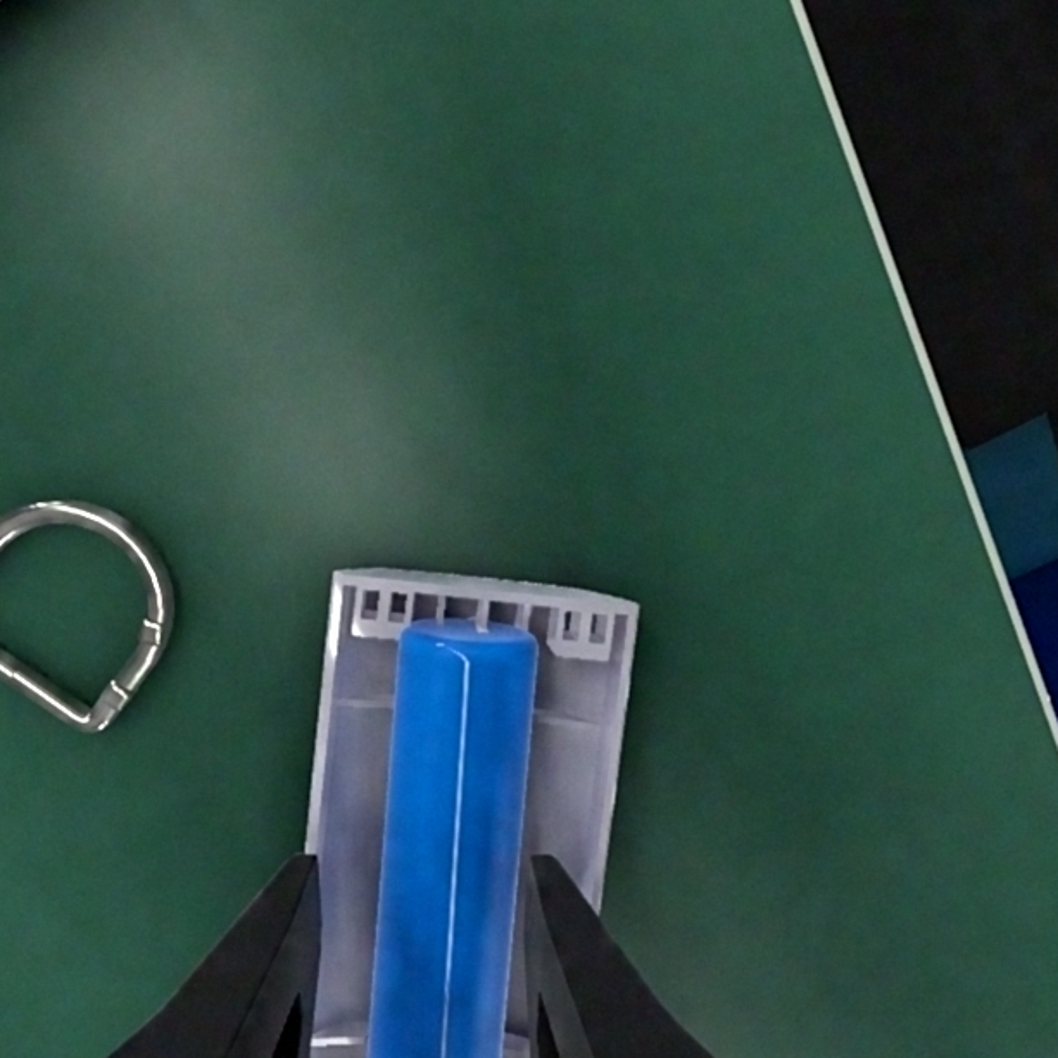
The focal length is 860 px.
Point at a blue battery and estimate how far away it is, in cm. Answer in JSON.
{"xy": [418, 970], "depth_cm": 10.9}
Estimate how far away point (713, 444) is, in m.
0.124
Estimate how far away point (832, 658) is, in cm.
13.1
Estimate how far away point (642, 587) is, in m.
0.128
